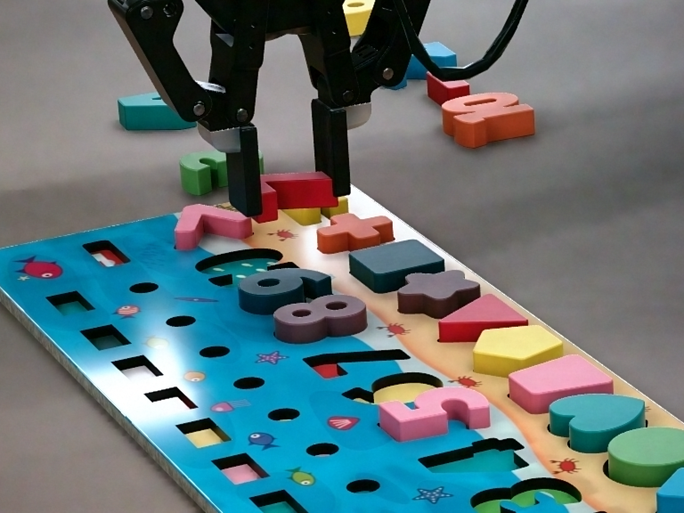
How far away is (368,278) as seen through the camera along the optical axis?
1445 mm

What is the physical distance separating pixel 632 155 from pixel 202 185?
19.8 cm

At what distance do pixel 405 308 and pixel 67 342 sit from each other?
13.7 centimetres

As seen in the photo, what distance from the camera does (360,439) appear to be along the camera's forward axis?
4.264ft

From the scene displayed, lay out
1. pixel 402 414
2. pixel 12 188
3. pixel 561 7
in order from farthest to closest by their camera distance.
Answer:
pixel 561 7 → pixel 12 188 → pixel 402 414

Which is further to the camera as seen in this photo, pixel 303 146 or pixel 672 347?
pixel 303 146

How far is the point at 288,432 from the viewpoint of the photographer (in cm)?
131.0

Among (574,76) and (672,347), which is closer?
(672,347)

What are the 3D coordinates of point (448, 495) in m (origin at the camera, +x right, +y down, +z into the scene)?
(0.038, 0.085, 1.247)

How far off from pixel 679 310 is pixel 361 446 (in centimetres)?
18.8

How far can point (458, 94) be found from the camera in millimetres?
1675

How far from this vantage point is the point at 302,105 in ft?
5.599

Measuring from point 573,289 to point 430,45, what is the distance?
0.317 metres

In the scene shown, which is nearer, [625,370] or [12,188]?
[625,370]

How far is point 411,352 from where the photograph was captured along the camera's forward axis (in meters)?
1.377

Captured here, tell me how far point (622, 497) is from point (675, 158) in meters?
0.385

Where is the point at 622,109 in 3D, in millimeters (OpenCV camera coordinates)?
(133, -70, 1667)

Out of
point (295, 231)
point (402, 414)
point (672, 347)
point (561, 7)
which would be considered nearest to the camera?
point (402, 414)

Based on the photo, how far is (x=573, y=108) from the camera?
1.674m

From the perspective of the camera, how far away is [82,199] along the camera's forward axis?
1.597 m

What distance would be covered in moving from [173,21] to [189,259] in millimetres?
142

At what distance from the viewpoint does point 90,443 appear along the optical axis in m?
1.331

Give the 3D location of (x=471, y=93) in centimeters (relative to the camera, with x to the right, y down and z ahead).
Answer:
(6.3, -7.9, 170.6)
